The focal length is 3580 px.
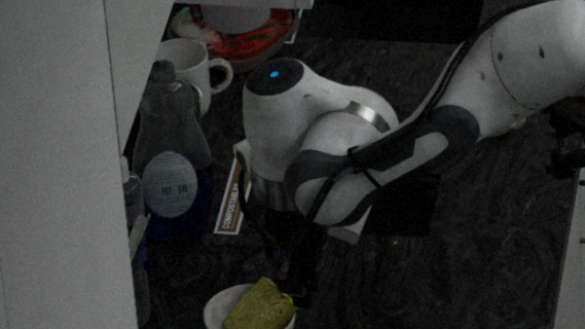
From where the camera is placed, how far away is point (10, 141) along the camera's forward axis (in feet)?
9.462

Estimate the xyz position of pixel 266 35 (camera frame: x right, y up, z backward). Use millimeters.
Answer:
(-36, 181, -5027)

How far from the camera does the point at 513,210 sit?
4.748 m

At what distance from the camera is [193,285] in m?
4.658

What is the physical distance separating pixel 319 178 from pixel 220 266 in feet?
2.178

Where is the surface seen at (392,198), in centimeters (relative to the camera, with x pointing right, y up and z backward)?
(14.0, -4.8, -500.4)

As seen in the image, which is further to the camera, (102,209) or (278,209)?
(278,209)

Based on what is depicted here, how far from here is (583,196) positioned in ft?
16.506

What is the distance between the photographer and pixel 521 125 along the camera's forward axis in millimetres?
4842

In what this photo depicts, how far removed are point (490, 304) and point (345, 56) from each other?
1.965ft

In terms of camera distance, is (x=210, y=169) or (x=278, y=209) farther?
(x=210, y=169)

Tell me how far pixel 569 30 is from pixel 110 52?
0.818 m

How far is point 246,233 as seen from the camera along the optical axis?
4739mm

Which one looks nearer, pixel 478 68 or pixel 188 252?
pixel 478 68

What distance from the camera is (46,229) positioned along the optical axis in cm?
302.4

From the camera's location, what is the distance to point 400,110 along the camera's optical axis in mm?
4943

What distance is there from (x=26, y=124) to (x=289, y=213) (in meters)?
1.307

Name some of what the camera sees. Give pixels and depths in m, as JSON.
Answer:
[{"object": "cupboard door", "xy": [66, 137], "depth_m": 3.077}]
